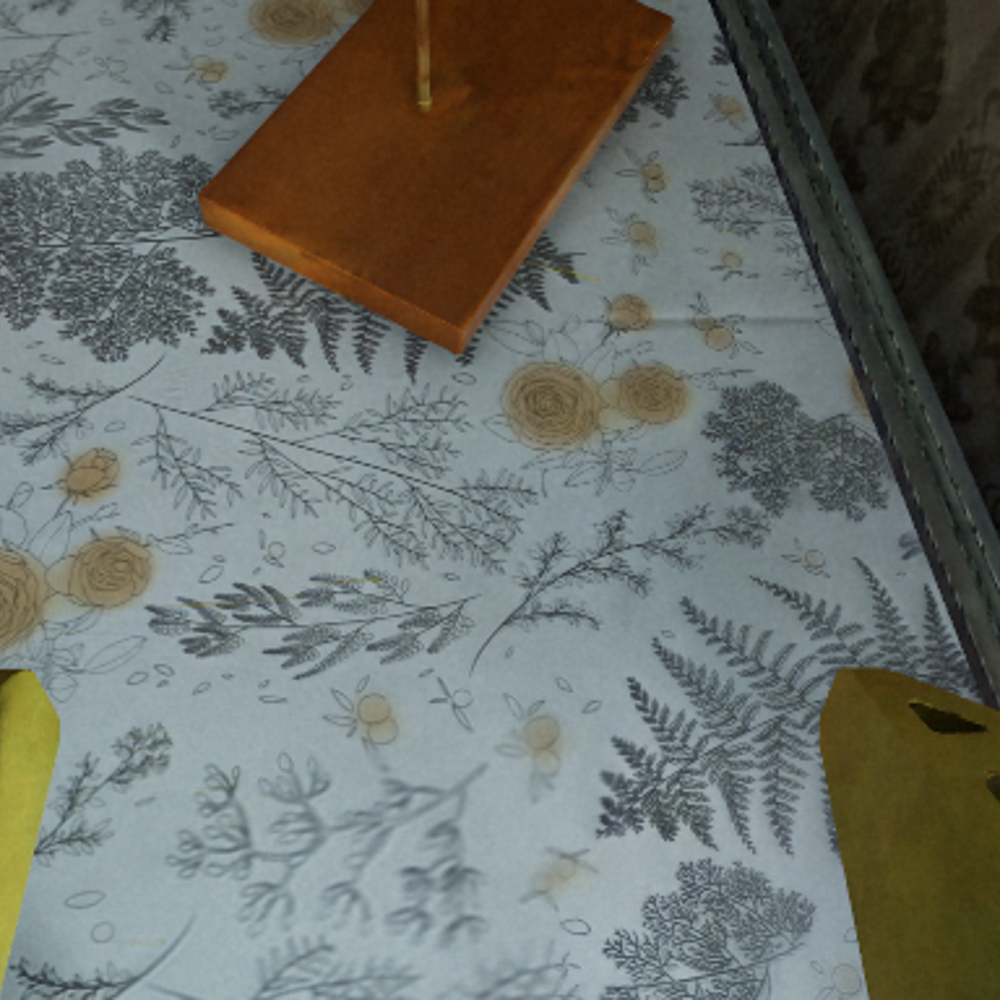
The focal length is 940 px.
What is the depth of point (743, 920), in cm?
30.6
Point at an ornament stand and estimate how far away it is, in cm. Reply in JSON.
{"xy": [334, 188], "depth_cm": 38.6}
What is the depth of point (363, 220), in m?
0.381
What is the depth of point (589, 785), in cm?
31.8
